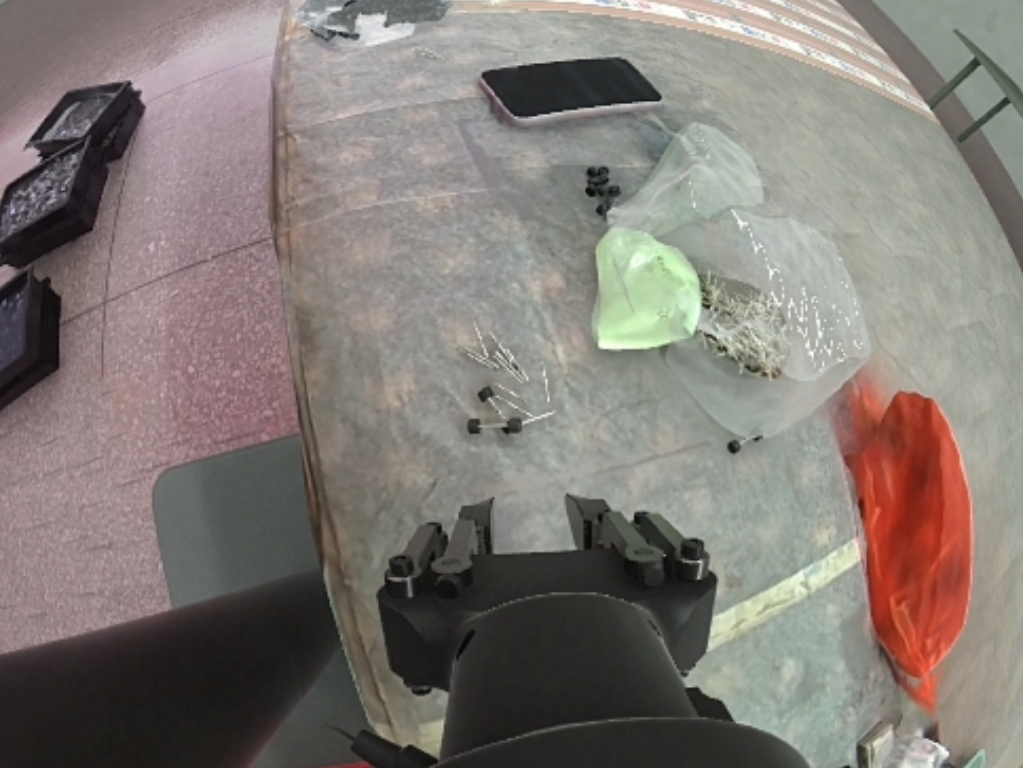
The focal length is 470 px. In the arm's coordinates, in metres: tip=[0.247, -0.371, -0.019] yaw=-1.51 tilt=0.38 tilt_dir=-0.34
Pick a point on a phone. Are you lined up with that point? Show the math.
Phone: at (540, 92)
Going straight down, the gripper lands at: (518, 505)
Gap right in the picture ≈ 0.035 m
Gap up in the picture ≈ 0.330 m
Picture right, in the arm's axes = (cos(yaw), sin(yaw)) = (cos(-1.51), sin(-1.51)) = (0.061, -0.998)
Picture up, in the arm's axes = (-sin(yaw), cos(yaw)) = (0.998, 0.061)
Move = gap right × picture right + gap up × picture up = 0.035 × (0.061, -0.998) + 0.330 × (0.998, 0.061) = (0.331, -0.015) m
Goal = tip + move = (0.247, -0.371) + (0.331, -0.015) = (0.578, -0.386) m
Distance to move = √(0.331² + (-0.015)²) = 0.331 m
Lined up (within 0.02 m)? 0.331 ≥ 0.02, so no
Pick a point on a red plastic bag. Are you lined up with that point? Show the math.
Red plastic bag: at (907, 513)
Going straight down, the gripper lands at: (518, 505)
Gap right in the picture ≈ 0.305 m
Gap up in the picture ≈ -0.034 m
Picture right, in the arm's axes = (cos(yaw), sin(yaw)) = (cos(-1.51), sin(-1.51)) = (0.061, -0.998)
Picture up, in the arm's axes = (-sin(yaw), cos(yaw)) = (0.998, 0.061)
Move = gap right × picture right + gap up × picture up = 0.305 × (0.061, -0.998) + (-0.034) × (0.998, 0.061) = (-0.015, -0.306) m
Goal = tip + move = (0.247, -0.371) + (-0.015, -0.306) = (0.232, -0.677) m
Distance to move = √((-0.015)² + (-0.306)²) = 0.306 m
Lined up (within 0.02 m)? 0.306 ≥ 0.02, so no
